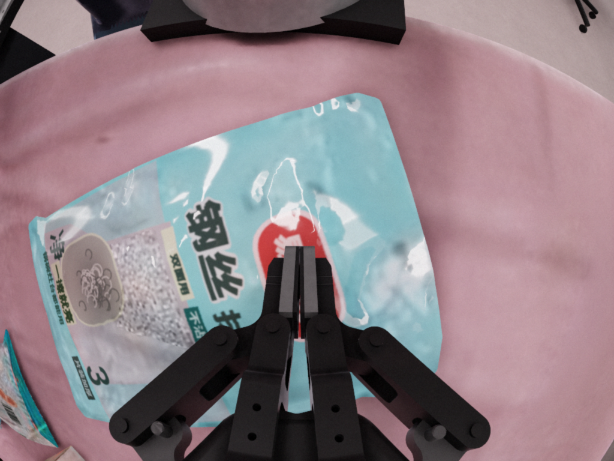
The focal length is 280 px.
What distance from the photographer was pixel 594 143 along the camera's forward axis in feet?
0.457

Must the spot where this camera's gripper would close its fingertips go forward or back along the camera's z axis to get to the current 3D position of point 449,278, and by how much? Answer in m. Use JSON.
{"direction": "forward", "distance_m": 0.018}

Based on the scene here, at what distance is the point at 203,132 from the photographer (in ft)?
0.488

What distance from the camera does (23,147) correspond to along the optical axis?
0.504 feet

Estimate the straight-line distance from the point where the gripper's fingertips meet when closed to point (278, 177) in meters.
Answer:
0.049

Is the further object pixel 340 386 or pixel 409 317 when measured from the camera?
pixel 409 317

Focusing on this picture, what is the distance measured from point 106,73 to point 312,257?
0.202 m

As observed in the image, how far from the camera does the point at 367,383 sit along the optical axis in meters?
0.095

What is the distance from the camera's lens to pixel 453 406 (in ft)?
0.225

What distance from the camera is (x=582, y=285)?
0.144 metres

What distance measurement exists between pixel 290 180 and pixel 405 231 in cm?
6.5

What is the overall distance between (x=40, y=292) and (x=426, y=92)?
326mm

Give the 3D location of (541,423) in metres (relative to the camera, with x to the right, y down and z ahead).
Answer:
(0.215, 0.177, 0.148)

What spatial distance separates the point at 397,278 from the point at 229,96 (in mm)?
140

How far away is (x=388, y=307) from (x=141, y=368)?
15.8 cm

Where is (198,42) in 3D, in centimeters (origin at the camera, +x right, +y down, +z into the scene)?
(-7.1, -12.3, 14.7)

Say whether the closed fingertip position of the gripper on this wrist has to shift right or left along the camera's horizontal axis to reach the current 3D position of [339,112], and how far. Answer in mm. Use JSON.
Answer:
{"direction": "right", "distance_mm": 20}

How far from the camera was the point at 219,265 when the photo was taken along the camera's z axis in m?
0.140

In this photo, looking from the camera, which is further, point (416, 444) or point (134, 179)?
point (134, 179)

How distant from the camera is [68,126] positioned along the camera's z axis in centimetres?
15.1

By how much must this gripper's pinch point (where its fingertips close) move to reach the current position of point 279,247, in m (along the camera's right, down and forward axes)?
(-0.011, -0.010, 0.012)

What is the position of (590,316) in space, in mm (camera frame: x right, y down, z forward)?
(243, 73, 144)

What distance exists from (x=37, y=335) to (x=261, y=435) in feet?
0.843

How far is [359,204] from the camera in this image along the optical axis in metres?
0.141

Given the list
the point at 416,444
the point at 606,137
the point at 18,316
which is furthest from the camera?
the point at 18,316

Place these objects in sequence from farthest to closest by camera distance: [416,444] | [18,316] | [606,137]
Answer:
1. [18,316]
2. [606,137]
3. [416,444]
